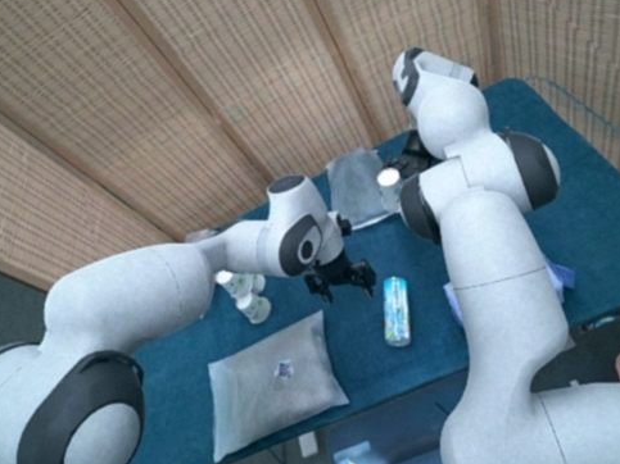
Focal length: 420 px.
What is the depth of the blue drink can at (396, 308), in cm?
95.7
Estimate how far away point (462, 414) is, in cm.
49.0
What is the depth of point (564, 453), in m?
0.430
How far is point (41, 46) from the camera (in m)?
1.180
